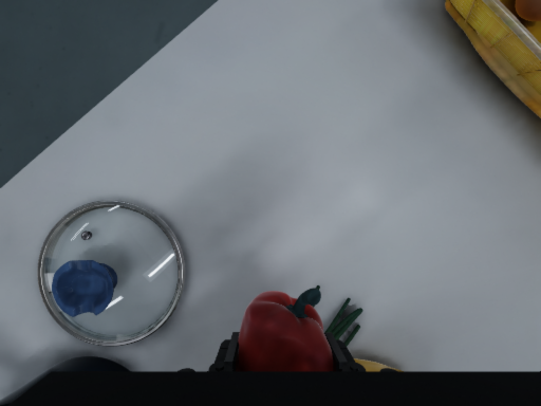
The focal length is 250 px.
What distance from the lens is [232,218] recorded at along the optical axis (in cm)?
30.8

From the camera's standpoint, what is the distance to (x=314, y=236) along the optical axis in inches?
12.11

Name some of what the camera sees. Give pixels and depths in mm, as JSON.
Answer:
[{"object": "green onion", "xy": [342, 326], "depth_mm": 297}, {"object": "glass pot lid", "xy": [123, 284], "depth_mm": 285}]

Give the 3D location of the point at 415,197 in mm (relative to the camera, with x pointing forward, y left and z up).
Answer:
(307, -175, 7)

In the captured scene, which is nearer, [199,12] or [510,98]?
[510,98]

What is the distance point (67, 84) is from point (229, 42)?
1.133 meters

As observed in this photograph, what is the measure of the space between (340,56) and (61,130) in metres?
1.219

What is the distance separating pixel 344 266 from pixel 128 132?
30.8cm

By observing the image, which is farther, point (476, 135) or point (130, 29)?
point (130, 29)

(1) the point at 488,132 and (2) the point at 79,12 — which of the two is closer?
(1) the point at 488,132

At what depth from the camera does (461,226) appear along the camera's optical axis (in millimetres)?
307

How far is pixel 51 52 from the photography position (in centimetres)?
105.4

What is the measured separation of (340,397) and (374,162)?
303mm

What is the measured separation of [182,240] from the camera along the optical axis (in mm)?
308

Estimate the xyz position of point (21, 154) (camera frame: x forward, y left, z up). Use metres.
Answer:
(1.059, 1.035, 0.200)

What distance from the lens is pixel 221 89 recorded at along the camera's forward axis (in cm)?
30.6

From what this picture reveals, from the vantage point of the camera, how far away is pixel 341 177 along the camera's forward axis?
1.006 ft

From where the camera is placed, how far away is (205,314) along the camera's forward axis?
12.16 inches
